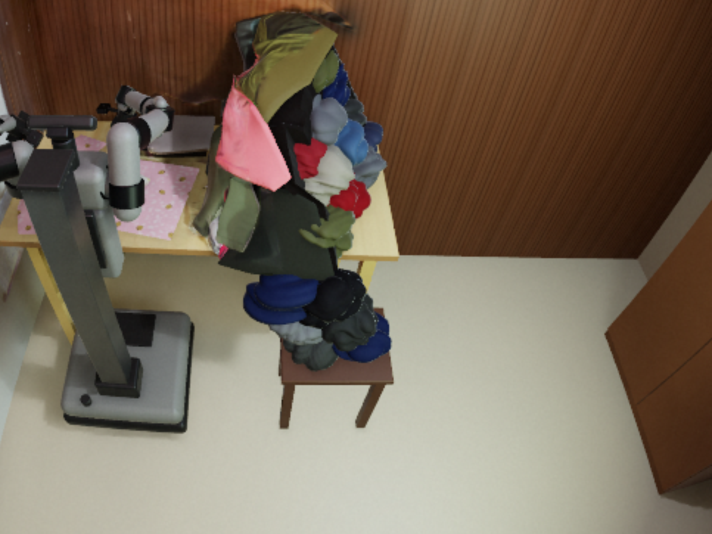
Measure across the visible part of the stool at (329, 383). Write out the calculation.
True size ≈ 36.6 cm
Endpoints: (281, 383), (393, 383)
Size in pixels = 393 - 281 = 112 px
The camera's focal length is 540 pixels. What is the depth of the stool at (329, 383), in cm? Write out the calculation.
Distance = focal length · true size / size in pixels = 540 · 36.6 / 112 = 176.5 cm
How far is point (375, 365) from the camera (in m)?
1.742
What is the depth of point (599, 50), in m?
1.921
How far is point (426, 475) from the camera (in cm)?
193.8
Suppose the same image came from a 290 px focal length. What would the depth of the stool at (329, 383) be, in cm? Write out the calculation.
Distance = focal length · true size / size in pixels = 290 · 36.6 / 112 = 94.8 cm
